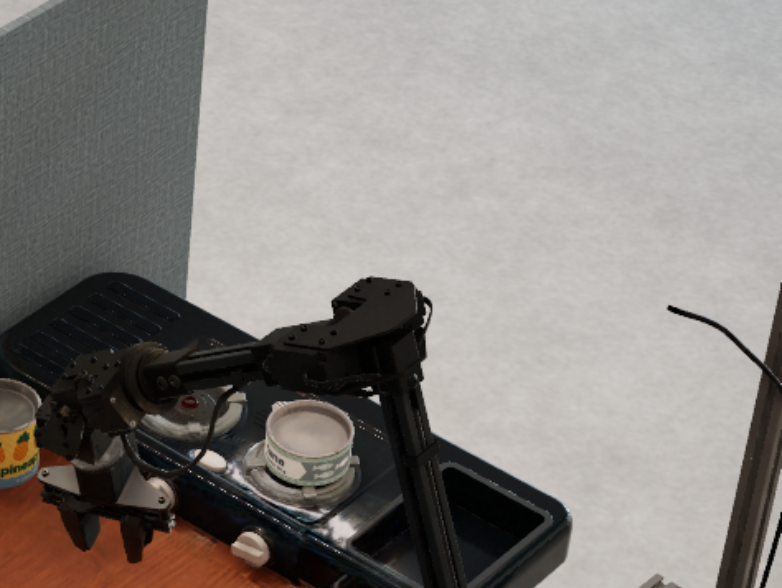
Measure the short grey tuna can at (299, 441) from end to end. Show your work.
Actual size ≈ 6.4 cm
Edges: (265, 439), (351, 445)
Size in pixels = √((351 - 265)² + (445 - 439)²) = 86 px
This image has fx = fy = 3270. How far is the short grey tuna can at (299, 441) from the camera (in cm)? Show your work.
Distance = focal length × actual size / size in pixels = 3270 × 6.4 / 86 = 243.3 cm
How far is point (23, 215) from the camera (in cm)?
257.2
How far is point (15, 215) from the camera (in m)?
2.563
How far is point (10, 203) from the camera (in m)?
2.550
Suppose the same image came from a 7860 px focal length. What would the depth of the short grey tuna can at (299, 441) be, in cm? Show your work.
Distance = focal length × actual size / size in pixels = 7860 × 6.4 / 86 = 584.9 cm
